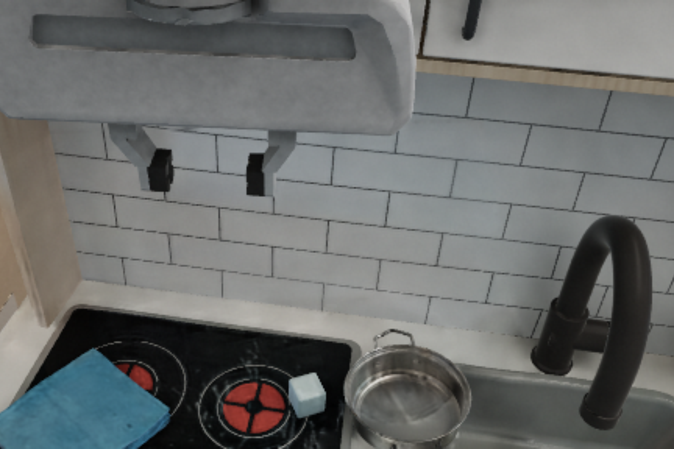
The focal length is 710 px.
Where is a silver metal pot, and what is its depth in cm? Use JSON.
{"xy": [418, 395], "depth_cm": 59.9}
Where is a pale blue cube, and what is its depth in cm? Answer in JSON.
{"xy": [305, 390], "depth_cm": 57.2}
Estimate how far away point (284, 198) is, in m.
0.615
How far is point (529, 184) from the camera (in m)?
0.571
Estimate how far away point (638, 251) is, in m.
0.470
